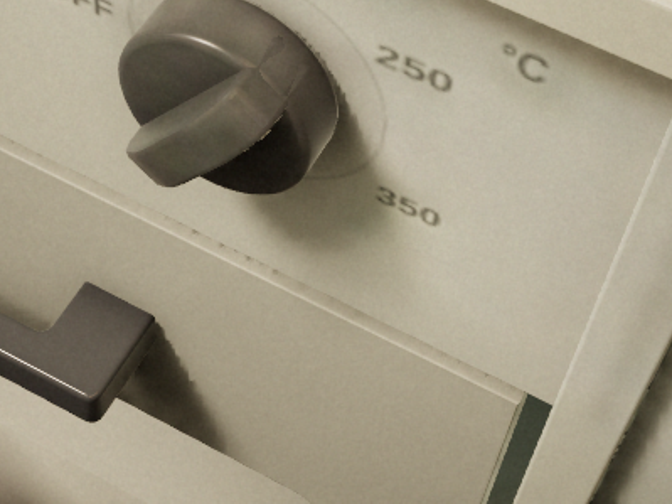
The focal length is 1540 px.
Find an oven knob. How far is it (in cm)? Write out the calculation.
Location: (181, 68)
Opposite edges: (119, 82), (336, 101)
Size in pixels = sqrt((336 - 119)^2 + (101 - 82)^2) = 218 px
Actual size ≈ 4.0 cm
Distance = focal length * actual size / size in pixels = 1540 * 4.0 / 218 = 28.3 cm
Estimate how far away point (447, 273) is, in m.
0.293
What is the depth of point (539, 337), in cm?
29.3
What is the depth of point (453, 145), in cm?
26.3
